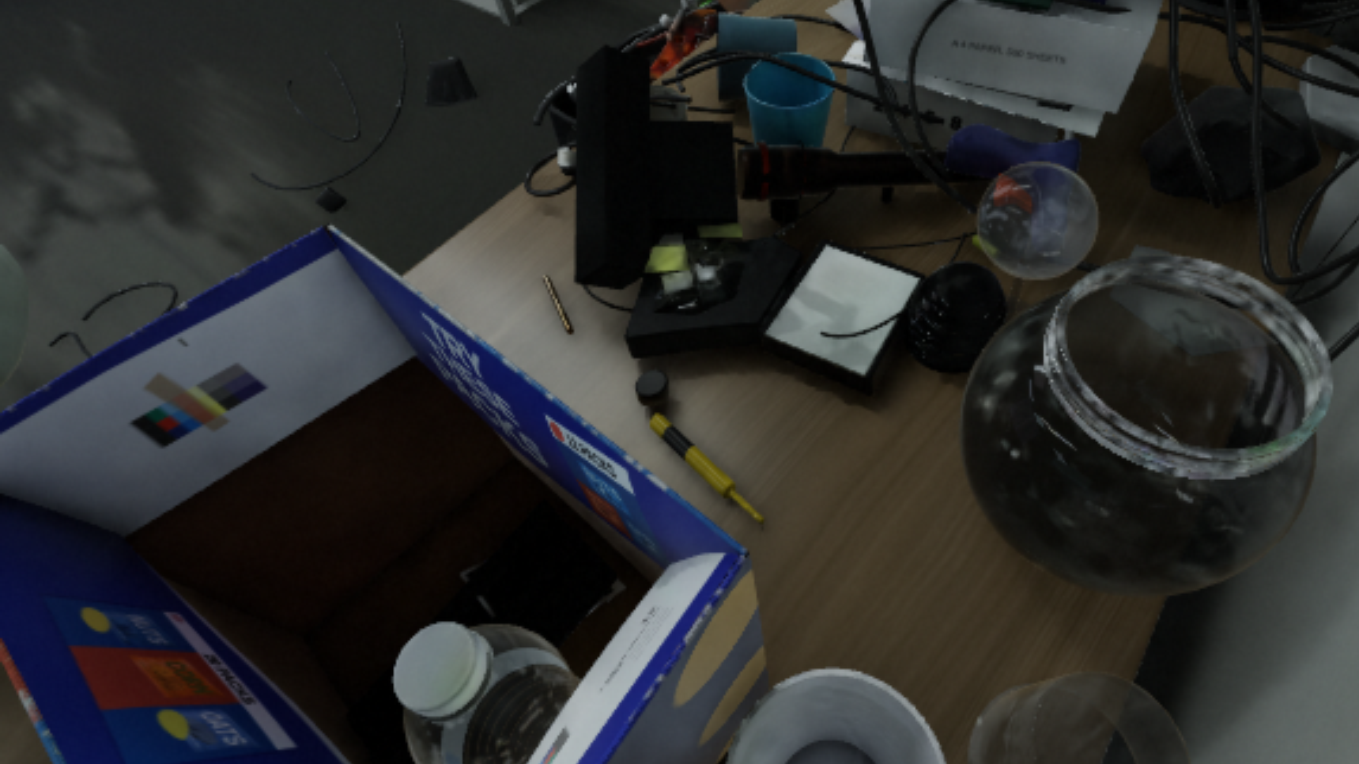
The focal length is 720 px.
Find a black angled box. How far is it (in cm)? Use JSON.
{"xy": [700, 293], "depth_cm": 53.9}
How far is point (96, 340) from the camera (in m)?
1.399
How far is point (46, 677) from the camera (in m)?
0.211
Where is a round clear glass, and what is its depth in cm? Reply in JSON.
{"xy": [1023, 243], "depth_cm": 43.9}
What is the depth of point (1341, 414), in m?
0.437
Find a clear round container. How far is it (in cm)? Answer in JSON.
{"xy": [1149, 478], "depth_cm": 32.7}
